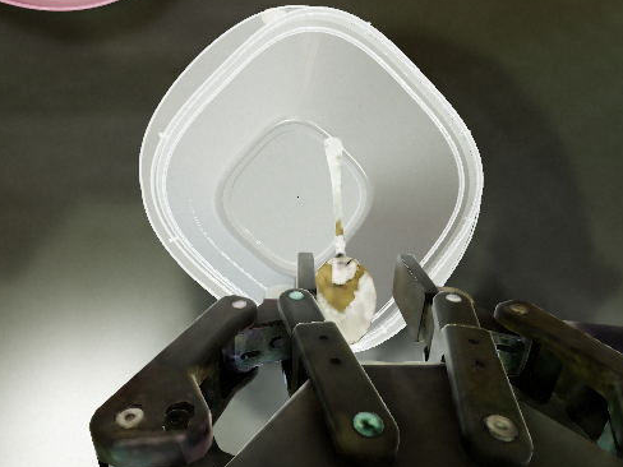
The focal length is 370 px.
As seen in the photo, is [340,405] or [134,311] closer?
[340,405]

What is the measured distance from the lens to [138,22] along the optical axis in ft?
0.821

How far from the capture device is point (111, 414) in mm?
73

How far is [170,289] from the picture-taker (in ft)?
0.833

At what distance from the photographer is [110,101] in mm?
246

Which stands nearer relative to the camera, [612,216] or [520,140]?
[520,140]

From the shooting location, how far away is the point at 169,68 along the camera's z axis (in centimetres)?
25.5

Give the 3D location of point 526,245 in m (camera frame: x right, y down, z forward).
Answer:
(0.179, 0.011, 0.321)

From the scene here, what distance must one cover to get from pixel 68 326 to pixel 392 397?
238 millimetres

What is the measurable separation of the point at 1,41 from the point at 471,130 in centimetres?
33.5

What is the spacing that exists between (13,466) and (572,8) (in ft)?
1.790

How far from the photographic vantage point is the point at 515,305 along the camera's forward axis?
4.81 inches

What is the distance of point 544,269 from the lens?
1.067 ft

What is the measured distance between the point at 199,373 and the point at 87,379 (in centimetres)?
20.4

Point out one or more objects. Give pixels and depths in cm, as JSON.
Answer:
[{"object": "spoon", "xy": [341, 294], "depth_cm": 21.3}]

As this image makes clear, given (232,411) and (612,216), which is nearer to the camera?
(232,411)

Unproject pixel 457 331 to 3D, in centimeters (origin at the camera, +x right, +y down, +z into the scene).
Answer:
(3.9, 2.6, 10.0)

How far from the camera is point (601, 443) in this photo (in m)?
0.091
